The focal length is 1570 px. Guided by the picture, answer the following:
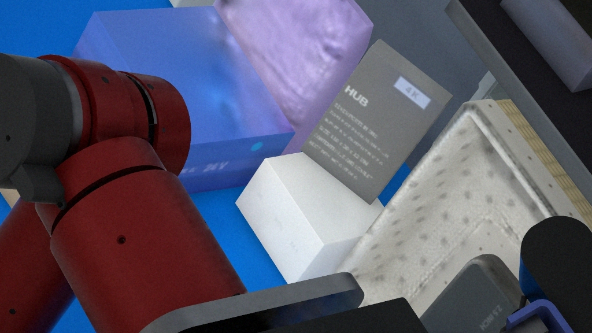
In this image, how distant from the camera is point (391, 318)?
1.039 meters

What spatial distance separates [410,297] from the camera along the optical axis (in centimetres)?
201.1

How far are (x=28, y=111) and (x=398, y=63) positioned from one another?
2.870 feet

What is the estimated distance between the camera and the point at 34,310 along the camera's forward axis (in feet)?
4.155

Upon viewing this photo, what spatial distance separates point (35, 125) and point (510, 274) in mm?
858

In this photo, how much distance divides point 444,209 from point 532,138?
18.6cm

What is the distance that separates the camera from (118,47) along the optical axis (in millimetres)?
1965

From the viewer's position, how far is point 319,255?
76.25 inches

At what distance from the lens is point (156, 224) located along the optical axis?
108.4 cm

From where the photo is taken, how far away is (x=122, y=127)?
3.791ft

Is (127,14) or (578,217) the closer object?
(578,217)

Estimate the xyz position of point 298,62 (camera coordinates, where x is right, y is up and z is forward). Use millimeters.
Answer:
(3, 135, 2034)

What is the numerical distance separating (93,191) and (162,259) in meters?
0.074

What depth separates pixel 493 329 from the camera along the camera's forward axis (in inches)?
71.66

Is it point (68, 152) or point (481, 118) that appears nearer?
point (68, 152)

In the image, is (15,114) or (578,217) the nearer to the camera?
(15,114)

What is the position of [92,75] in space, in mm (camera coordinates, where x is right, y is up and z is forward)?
(-150, 67, 1152)
